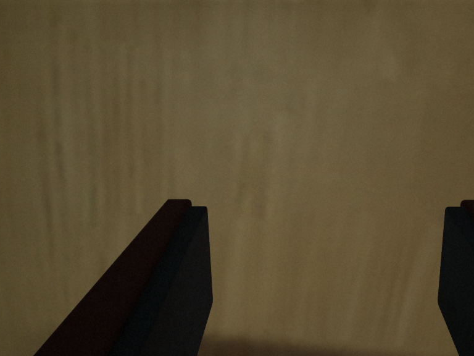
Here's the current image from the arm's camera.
Query: Which direction, up or down in its own view, must the hand go to point right at the spot at pixel (86, 275)? Answer in JSON.
Result: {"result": "down"}
Query: With 30 centimeters more along my pointing direction, would I still be short of the spot at pixel (86, 275)? Answer in JSON.
Result: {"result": false}
Query: Gripper pointing at the spot at pixel (274, 102) with under 3.4 centimeters of offset from its axis? Answer in JSON.
Result: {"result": true}
